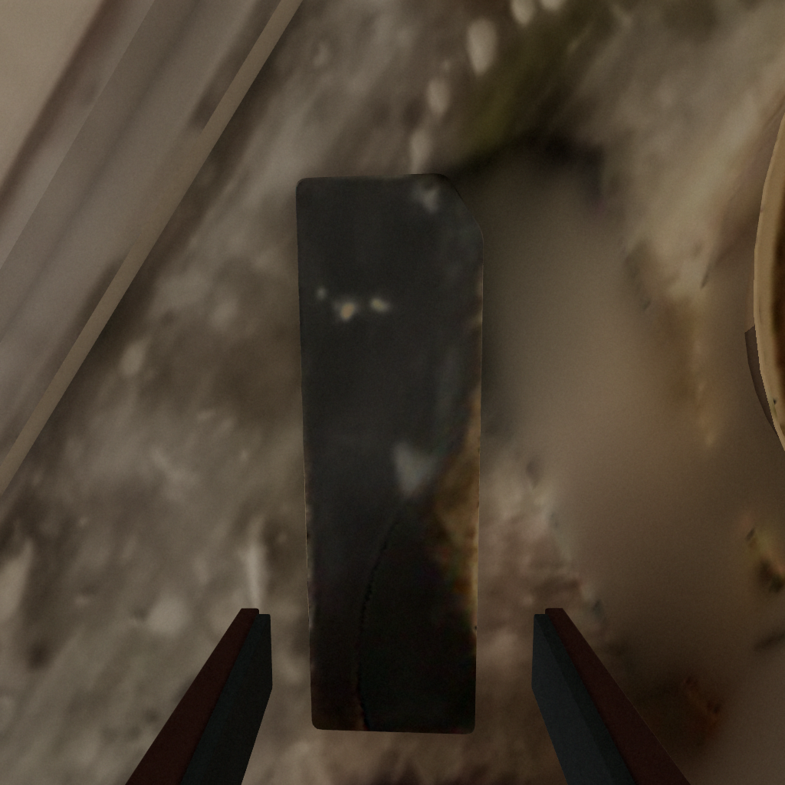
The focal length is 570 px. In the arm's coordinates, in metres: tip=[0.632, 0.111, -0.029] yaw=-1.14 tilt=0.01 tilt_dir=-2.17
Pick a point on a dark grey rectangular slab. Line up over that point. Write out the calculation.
Dark grey rectangular slab: at (407, 636)
Where the gripper would land: (400, 607)
Gap right in the image ~ 0.002 m
Gap up in the image ~ -0.008 m
Image right, in the arm's axes = (cos(yaw), sin(yaw)) = (cos(-1.14), sin(-1.14)) = (0.418, -0.909)
Image up, in the arm's axes = (-sin(yaw), cos(yaw)) = (0.909, 0.418)
Move = gap right * image right + gap up * image up = 0.002 * (0.418, -0.909) + (-0.008) * (0.909, 0.418) = (-0.006, -0.005) m
Target = tip + move = (0.632, 0.111) + (-0.006, -0.005) = (0.626, 0.106) m
Distance to move = sqrt((-0.006)**2 + (-0.005)**2) = 0.008 m
Lined up before moving (within 0.02 m)? 0.008 < 0.02, so yes
